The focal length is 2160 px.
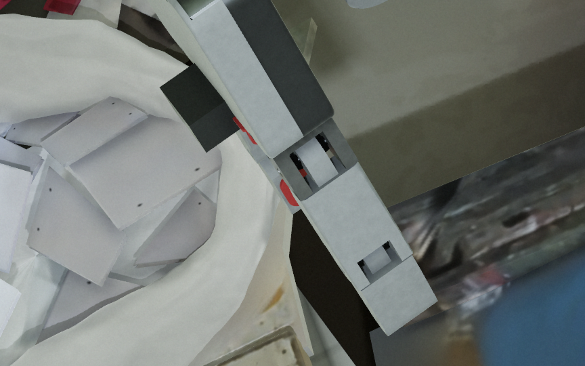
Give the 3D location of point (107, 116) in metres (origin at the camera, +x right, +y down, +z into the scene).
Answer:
(-0.137, -0.049, 1.601)

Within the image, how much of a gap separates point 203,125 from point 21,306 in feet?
1.689

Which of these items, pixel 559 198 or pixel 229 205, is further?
pixel 559 198

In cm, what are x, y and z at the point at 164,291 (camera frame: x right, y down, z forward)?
(-9.1, 7.8, 154.4)

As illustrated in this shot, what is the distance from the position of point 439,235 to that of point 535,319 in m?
0.129

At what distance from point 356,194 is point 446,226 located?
71.4cm

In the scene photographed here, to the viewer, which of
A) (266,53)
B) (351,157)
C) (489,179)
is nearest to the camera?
(266,53)

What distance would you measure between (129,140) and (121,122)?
16 mm

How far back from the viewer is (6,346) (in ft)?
5.199

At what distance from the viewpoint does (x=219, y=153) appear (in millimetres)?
1598

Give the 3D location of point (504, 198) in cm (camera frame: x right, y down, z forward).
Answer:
(18.1, 1.4, 184.8)

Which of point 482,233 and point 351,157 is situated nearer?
point 351,157

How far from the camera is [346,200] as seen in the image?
1135 mm

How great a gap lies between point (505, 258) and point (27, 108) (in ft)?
1.396

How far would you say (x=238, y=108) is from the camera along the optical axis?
1.069 metres

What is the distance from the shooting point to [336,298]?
2.037 metres

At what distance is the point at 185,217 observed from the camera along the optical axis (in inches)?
62.67

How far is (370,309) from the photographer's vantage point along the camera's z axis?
1.199 m

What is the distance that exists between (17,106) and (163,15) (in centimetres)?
51.0

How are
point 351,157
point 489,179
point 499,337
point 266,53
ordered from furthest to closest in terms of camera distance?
point 489,179 > point 499,337 > point 351,157 > point 266,53

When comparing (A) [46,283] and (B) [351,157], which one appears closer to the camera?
(B) [351,157]

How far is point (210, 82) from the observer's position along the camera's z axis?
3.741ft

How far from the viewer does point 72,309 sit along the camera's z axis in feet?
5.149
